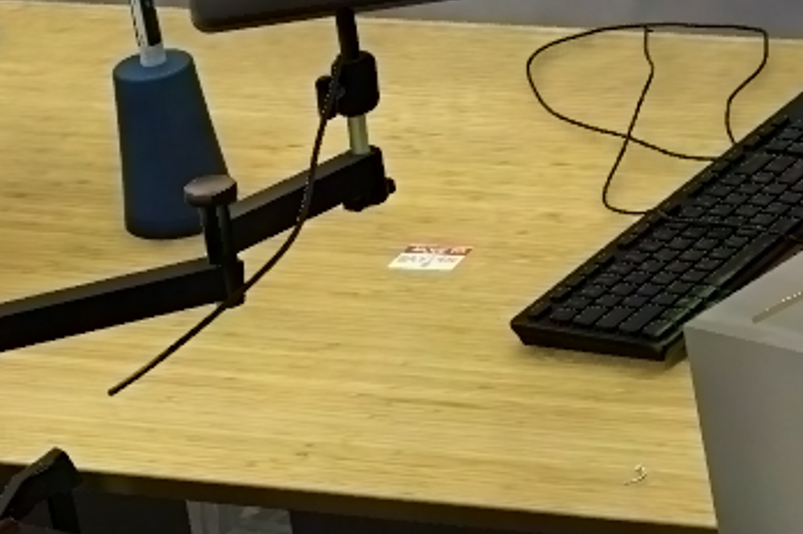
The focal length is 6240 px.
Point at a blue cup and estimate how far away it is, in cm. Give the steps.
Pixel: (164, 100)
Endpoints: (120, 148), (218, 140)
Size in pixels = sqrt((218 - 120)**2 + (148 - 140)**2) = 98 px
True size ~ 7.2 cm
Distance from the camera = focal length * true size / size in pixels = 6240 * 7.2 / 98 = 458.4 cm
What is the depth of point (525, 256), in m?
4.44
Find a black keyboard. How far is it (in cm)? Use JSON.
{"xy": [778, 180], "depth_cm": 443.7}
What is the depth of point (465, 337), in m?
4.33
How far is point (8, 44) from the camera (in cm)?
497.3
